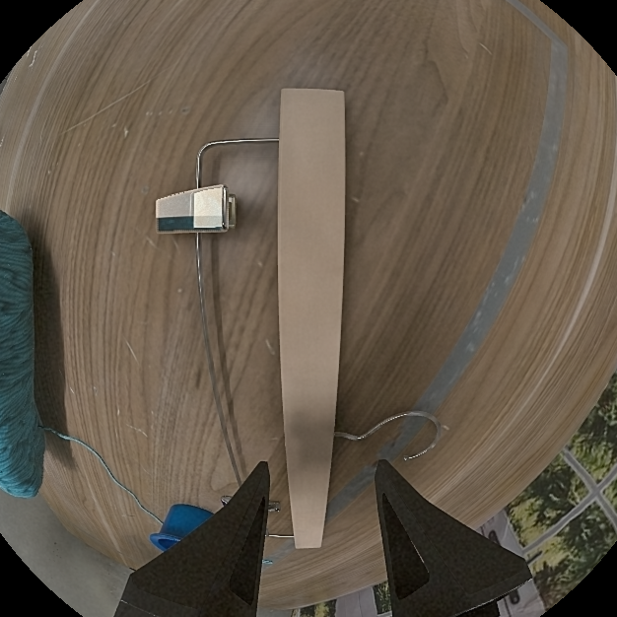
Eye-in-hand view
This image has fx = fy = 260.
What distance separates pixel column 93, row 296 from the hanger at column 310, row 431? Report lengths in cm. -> 15.3 cm
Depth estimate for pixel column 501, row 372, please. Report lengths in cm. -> 14.2 cm
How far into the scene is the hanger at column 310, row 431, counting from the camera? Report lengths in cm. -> 13.3 cm
